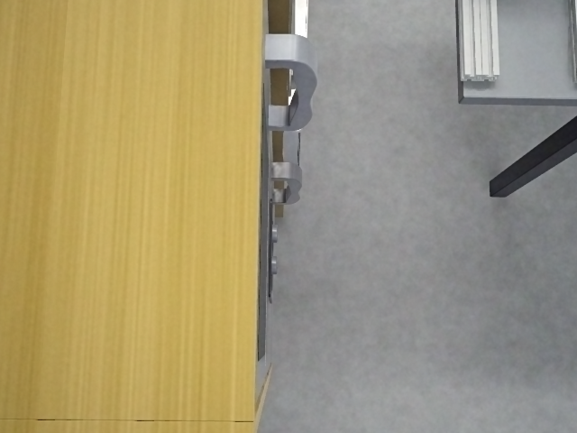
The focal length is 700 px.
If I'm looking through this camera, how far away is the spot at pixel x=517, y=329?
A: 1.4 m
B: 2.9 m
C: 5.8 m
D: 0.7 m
A
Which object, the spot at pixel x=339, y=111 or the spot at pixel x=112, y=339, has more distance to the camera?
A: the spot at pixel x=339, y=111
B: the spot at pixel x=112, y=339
A
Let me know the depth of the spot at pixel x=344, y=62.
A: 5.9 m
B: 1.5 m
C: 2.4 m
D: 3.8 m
B
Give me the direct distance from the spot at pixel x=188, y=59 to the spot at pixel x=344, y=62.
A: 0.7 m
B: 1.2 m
B
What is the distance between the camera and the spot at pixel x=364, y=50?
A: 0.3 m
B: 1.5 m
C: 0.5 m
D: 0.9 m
B
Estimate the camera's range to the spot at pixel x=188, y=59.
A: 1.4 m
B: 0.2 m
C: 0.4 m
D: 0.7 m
C
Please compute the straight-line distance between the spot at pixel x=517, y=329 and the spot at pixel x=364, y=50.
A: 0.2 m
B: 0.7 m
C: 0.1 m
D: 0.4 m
B
